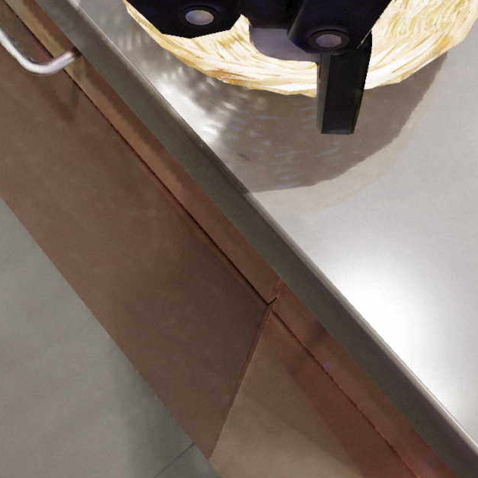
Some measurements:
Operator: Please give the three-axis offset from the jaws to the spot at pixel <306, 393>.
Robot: Left by 1.6 centimeters, down by 1.8 centimeters, forward by 40.2 centimeters
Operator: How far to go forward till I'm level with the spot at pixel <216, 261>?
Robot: Approximately 35.8 centimeters
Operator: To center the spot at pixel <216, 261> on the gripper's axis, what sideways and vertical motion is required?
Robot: Left by 7.0 centimeters, up by 5.6 centimeters
